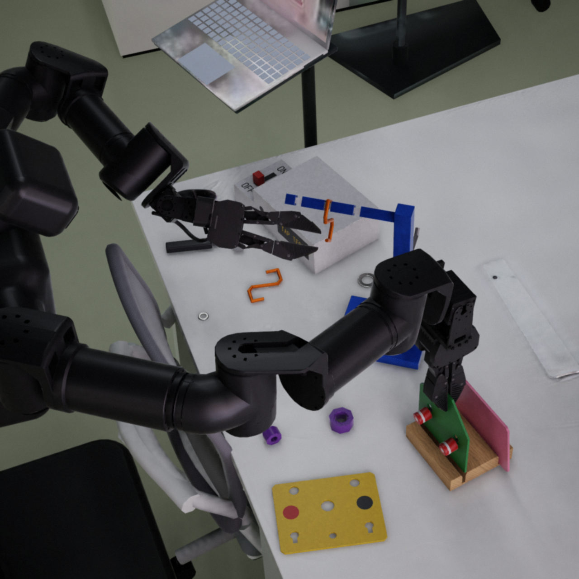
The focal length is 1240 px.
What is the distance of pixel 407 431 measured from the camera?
81.83 inches

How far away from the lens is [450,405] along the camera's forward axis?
6.358 ft

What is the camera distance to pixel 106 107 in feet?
7.11

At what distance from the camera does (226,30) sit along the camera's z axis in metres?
2.62

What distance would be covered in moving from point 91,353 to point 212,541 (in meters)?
1.18

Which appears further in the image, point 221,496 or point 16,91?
point 221,496

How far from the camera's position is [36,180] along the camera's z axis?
5.464 ft

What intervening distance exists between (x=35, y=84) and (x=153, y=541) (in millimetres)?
925

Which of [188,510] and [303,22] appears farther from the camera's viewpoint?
[303,22]

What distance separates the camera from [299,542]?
196.1 cm

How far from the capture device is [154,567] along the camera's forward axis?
2.43 m

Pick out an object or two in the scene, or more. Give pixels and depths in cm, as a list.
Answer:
- yellow plate [350,522]: 198.2 cm
- pink plate [498,443]: 199.6 cm
- purple octagonal ring [339,413]: 211.4 cm
- laptop [255,56]: 254.9 cm
- blue stand [402,220]: 201.0 cm
- translucent flat strip [523,303]: 228.6 cm

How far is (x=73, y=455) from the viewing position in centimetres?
261.9

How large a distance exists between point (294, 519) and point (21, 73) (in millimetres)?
895

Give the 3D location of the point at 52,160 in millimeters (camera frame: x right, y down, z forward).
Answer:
(-331, -180, 1739)

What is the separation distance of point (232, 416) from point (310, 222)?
591 millimetres

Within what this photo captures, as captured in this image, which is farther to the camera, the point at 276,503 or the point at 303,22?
the point at 303,22

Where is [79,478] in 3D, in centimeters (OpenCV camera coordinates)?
(-43.5, 39.2, 257.9)
